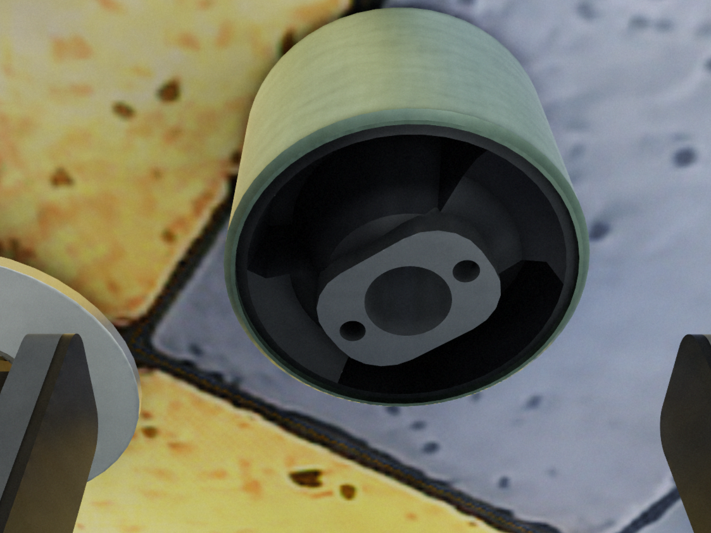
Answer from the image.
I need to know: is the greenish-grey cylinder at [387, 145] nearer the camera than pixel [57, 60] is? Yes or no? yes
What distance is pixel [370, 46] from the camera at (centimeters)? 16.5
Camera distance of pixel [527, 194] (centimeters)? 15.4
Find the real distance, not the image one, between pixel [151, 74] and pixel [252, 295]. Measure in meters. 0.060
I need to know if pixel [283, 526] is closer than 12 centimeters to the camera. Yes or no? no
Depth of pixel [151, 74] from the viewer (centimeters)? 19.5
